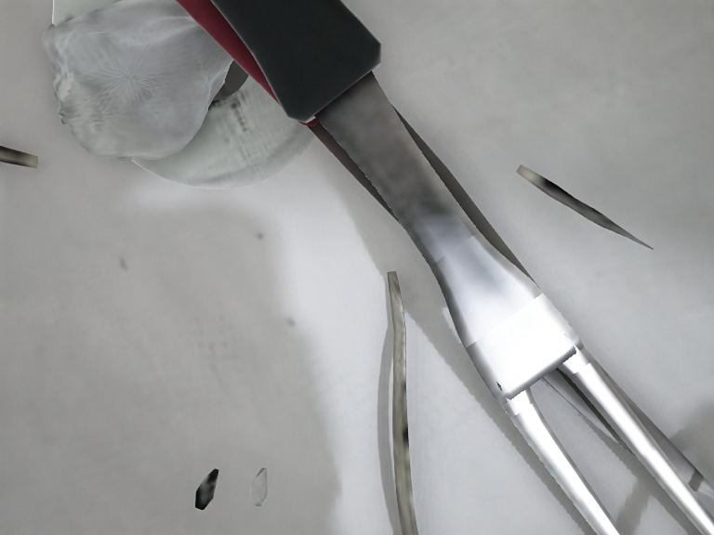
The black handled carving fork seen at <509, 314> lies at roughly 10.3 cm from the camera.
The segment joining the spot at <13, 163> and the black handled carving fork seen at <509, 314> has a length of 10.6 cm.
For the spot at <182, 132> versus the spot at <474, 266>, closer to the camera is the spot at <474, 266>.
Seen from the camera, the spot at <663, 457> lies at a depth of 10.8 cm.
